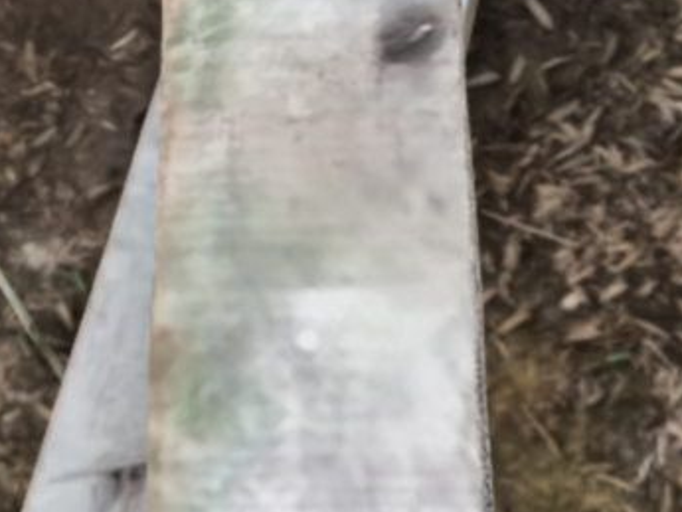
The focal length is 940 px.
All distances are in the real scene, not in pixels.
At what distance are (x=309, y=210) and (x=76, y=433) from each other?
82 mm

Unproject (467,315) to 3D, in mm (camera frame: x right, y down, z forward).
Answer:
(24, 11, 176)

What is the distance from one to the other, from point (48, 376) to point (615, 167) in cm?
15.8

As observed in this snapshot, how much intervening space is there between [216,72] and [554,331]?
104 mm

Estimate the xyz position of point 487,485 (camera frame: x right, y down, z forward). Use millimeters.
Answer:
(26, 41, 167)

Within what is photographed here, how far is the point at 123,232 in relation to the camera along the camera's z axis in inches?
9.12

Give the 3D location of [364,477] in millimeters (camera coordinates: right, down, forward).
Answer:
(4, 40, 167)

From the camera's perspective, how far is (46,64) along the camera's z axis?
0.916 ft

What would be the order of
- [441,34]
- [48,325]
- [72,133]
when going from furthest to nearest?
1. [72,133]
2. [48,325]
3. [441,34]

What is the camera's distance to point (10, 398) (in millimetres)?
244

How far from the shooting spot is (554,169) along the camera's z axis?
24.8 centimetres

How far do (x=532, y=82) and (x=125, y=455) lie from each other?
14.4 cm

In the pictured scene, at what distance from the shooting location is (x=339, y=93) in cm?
19.2

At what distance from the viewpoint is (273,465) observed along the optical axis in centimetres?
16.7

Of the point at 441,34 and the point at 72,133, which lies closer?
the point at 441,34

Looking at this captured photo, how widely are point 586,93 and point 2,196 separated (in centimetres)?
16.4

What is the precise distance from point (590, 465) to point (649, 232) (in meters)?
0.06

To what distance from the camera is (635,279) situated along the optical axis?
9.29 inches

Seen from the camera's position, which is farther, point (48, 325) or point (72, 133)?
point (72, 133)

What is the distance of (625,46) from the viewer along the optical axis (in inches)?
10.07

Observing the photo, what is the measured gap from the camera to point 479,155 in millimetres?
254

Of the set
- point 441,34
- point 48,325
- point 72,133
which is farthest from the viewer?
point 72,133
